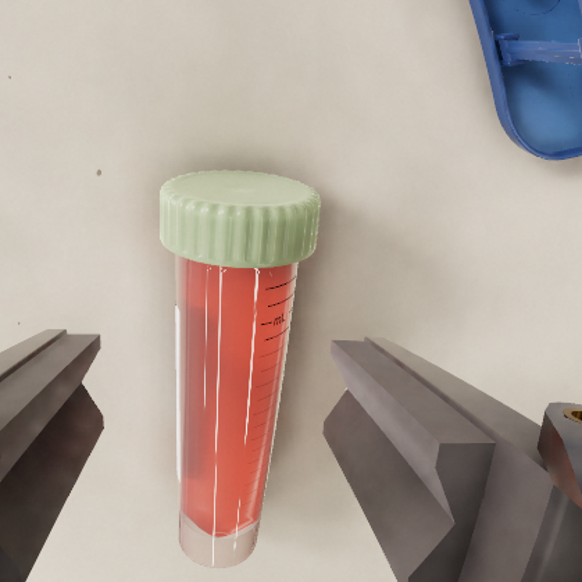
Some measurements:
What's the depth of the red test tube at (249, 352) in this frame? (Unit: centimetres) Answer: 11.2
what depth is the surface at (267, 522) at
(Unit: centimetres) Answer: 17.8
Need the farther of the surface at (366, 260) and the surface at (239, 568) from the camera. Answer: surface at (239, 568)
Distance of the surface at (239, 568) relative to the red test tube at (249, 352)? (Unit: centimetres) Answer: 12.7
Which has more distance from the camera: the surface at (120, 285) or the surface at (21, 43)? Answer: surface at (120, 285)
What is the distance between the camera and the surface at (332, 81)? (Unit: centimetres) Answer: 11.8
From where this photo was taken, how far away is the surface at (297, 154)? (Unit: centimetres) Answer: 12.5
